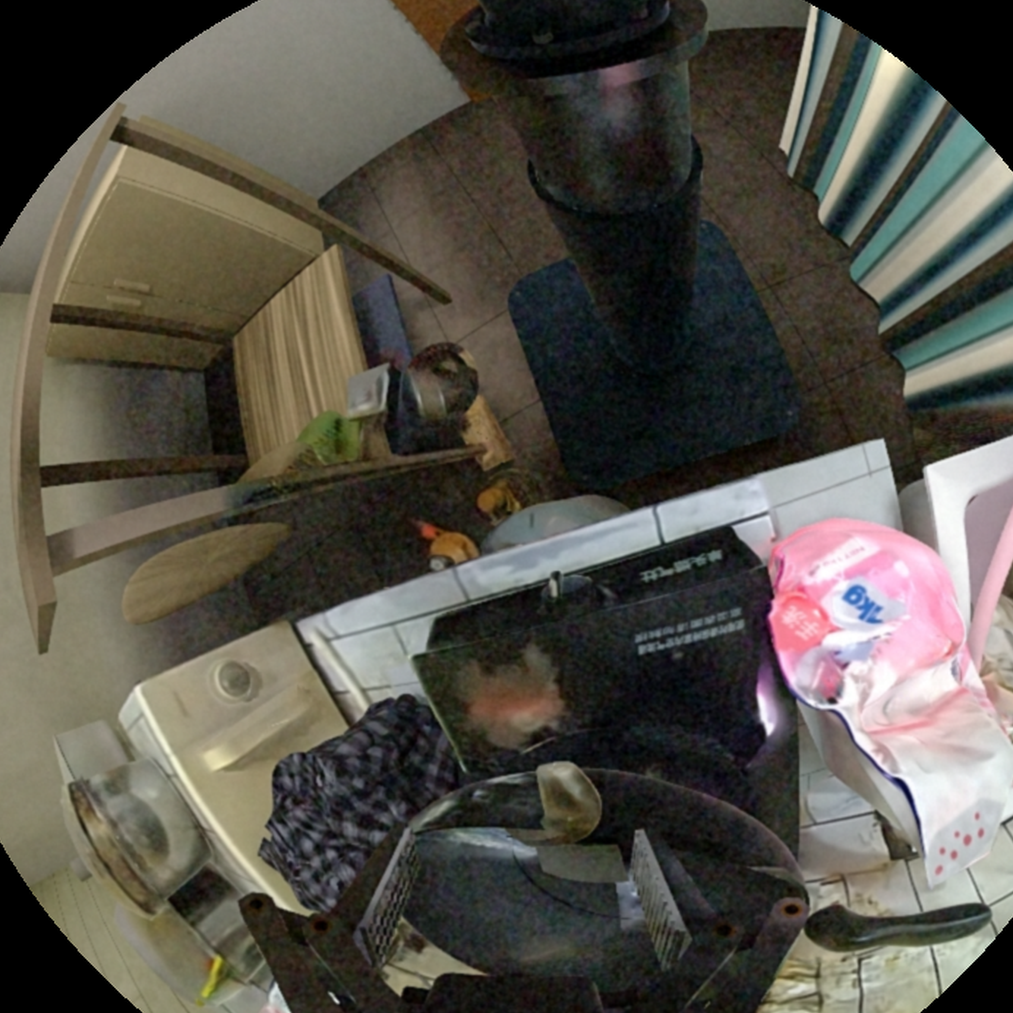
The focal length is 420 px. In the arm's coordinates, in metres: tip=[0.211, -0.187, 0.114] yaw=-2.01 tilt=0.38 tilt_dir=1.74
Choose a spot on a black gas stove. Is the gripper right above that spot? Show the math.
Black gas stove: at (596, 668)
Where the gripper would land: (600, 665)
Gap right in the image ≈ -0.003 m
Gap up in the image ≈ -0.004 m
Image right, in the arm's axes = (cos(yaw), sin(yaw)) = (cos(-2.01), sin(-2.01)) = (-0.425, -0.905)
Image up, in the arm's axes = (-sin(yaw), cos(yaw)) = (0.905, -0.425)
Move = gap right × image right + gap up × image up = -0.003 × (-0.425, -0.905) + (-0.004) × (0.905, -0.425) = (-0.002, 0.004) m
Target = tip + move = (0.211, -0.187) + (-0.002, 0.004) = (0.209, -0.183) m
Length of the move = √((-0.002)² + 0.004²) = 0.004 m
Lined up (within 0.02 m)? 0.004 < 0.02, so yes
